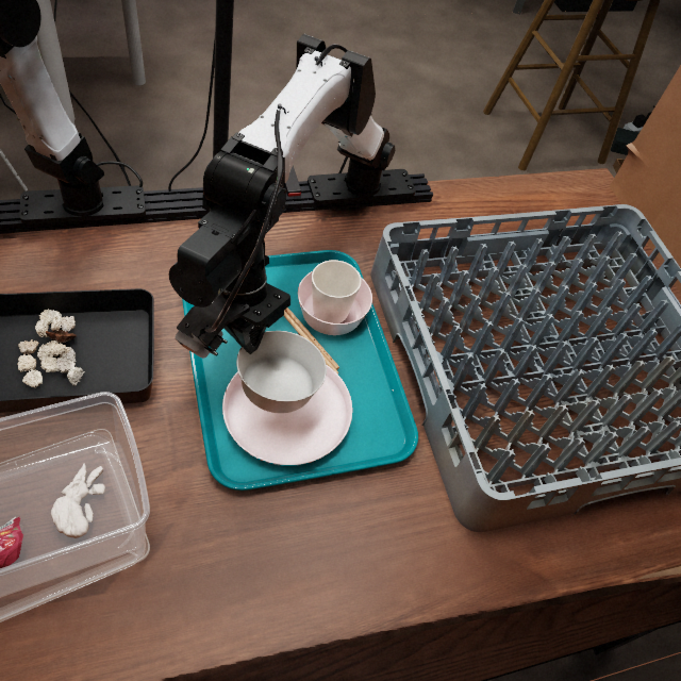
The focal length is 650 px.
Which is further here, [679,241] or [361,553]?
[679,241]

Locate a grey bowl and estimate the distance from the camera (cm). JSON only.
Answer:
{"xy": [299, 372], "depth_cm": 91.8}

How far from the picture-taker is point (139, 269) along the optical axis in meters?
1.085

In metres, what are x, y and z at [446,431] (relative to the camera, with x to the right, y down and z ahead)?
(0.148, 0.127, 0.911)

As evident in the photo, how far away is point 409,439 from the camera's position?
0.946 m

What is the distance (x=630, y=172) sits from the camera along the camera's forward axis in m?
1.314

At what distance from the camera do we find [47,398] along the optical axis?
34.56 inches

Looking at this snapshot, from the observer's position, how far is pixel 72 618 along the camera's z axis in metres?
0.762

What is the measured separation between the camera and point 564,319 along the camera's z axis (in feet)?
3.603

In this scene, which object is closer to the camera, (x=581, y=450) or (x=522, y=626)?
(x=522, y=626)

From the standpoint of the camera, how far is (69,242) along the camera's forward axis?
1101mm

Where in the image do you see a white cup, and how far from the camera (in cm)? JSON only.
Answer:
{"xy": [344, 282], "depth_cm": 105.1}

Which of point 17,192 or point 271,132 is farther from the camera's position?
point 17,192

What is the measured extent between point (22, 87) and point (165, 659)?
738 millimetres

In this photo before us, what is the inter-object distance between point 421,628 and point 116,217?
804 mm

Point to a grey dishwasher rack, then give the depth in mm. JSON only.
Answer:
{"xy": [629, 225], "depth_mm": 1199}

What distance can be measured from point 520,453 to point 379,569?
0.926ft

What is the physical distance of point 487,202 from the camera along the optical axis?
1299 millimetres

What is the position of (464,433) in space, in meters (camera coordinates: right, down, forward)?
(0.163, 0.122, 0.859)

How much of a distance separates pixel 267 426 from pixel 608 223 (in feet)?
2.425
